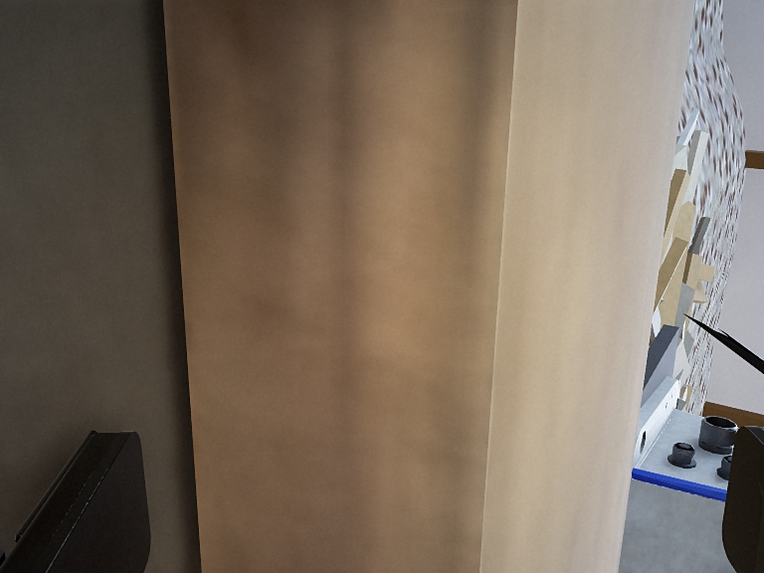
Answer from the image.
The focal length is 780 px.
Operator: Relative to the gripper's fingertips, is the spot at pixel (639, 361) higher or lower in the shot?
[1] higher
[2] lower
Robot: [1] higher
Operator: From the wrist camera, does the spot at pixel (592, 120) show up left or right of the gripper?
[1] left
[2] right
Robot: [2] right
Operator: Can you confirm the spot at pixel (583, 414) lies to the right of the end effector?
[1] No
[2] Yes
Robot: [2] Yes
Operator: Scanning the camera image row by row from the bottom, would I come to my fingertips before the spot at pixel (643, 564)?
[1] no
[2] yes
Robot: [1] no
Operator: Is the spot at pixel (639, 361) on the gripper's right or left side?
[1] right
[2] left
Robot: [1] right
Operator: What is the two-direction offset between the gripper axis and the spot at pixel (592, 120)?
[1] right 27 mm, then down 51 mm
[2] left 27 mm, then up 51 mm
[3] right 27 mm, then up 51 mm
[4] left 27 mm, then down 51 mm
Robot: [3] right 27 mm, then up 51 mm
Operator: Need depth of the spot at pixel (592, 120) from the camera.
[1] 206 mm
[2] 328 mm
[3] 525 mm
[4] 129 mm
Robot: [4] 129 mm
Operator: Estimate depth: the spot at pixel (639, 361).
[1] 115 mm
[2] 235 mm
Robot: [2] 235 mm
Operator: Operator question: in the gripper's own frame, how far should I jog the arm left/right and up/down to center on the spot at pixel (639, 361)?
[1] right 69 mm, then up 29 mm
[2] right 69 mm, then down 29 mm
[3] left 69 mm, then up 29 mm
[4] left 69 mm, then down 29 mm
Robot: [2] right 69 mm, then down 29 mm
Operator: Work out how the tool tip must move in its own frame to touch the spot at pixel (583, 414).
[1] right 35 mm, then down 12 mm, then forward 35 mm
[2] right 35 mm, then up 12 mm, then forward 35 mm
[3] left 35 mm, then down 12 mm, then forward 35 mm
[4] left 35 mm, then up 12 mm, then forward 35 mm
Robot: [1] right 35 mm, then down 12 mm, then forward 35 mm
